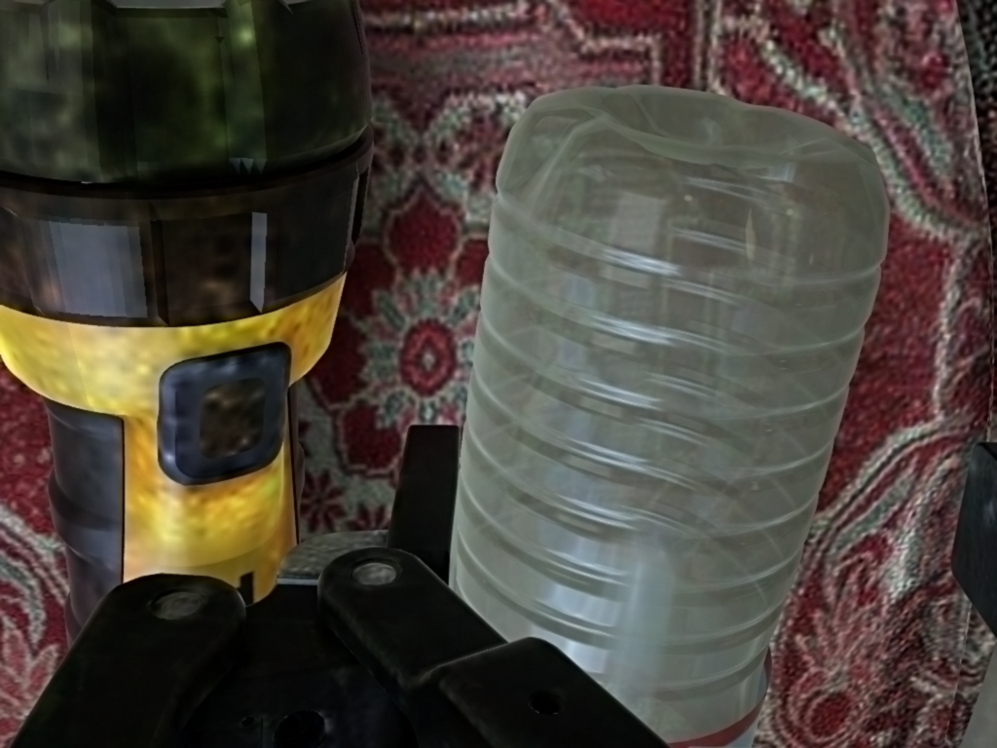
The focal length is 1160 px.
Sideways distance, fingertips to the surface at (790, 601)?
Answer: right 4.0 centimeters
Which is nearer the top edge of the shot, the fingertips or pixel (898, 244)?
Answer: pixel (898, 244)
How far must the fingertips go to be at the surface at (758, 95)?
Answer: about 8.9 centimeters
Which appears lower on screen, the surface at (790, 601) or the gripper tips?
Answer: the surface at (790, 601)
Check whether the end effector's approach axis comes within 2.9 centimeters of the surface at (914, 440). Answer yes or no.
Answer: no
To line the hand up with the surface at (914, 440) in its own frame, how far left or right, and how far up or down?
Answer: right 6.3 centimeters, then down 3.2 centimeters
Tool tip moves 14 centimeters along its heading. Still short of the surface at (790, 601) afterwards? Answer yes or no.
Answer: no
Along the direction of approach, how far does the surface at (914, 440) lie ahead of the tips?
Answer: about 7.7 centimeters
